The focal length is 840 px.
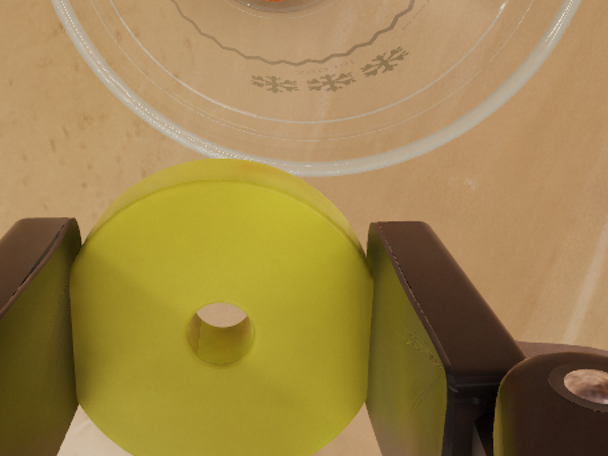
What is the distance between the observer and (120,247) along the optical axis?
0.296ft

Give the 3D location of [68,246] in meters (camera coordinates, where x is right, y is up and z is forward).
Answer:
(-0.026, -0.002, 0.090)

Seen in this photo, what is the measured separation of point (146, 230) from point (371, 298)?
0.084 feet

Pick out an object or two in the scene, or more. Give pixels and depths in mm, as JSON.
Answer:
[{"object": "yellow disc", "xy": [299, 368], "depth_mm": 96}]

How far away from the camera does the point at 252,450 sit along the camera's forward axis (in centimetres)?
9.9

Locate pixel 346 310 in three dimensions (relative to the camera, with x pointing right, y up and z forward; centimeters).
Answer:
(0.5, -0.9, 9.4)

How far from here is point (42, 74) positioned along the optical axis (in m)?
0.24

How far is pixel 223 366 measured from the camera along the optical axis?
9.6cm

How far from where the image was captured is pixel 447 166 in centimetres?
26.4

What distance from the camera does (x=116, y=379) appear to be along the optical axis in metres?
0.10

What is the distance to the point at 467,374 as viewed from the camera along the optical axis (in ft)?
0.21

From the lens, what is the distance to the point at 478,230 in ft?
0.89

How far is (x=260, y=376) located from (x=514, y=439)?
50mm

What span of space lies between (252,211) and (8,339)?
3.0 centimetres
